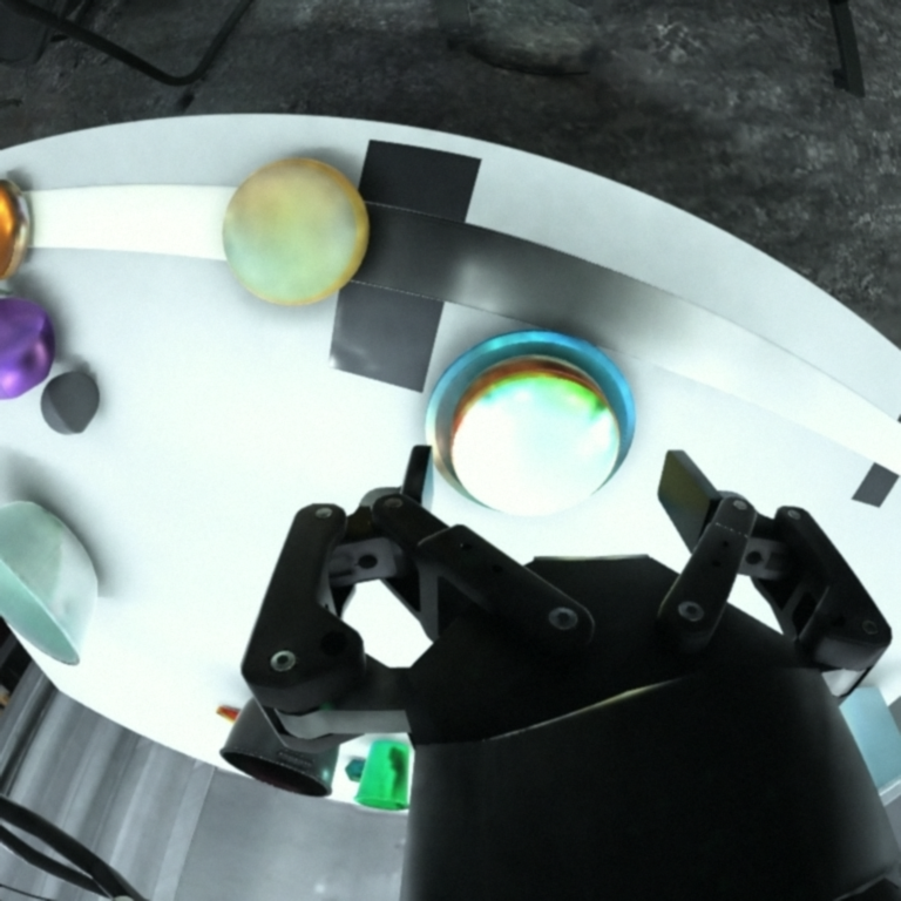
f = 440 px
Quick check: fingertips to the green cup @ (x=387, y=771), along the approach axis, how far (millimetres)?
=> ~34 millimetres.
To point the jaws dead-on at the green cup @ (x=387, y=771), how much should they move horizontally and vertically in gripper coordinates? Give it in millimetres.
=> Left: 108 millimetres, then down: 404 millimetres.
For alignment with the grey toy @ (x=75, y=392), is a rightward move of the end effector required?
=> No.
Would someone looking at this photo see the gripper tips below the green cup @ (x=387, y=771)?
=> No.
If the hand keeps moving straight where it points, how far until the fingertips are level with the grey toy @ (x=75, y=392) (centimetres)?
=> ~2.1 centimetres.
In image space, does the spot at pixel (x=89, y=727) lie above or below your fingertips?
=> Below.
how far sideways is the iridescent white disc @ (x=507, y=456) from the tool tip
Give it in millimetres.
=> Left: 15 millimetres.
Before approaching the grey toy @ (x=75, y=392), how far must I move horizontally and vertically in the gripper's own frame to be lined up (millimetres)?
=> Left: 260 millimetres, then up: 22 millimetres.
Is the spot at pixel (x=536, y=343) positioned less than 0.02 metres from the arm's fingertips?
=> No.
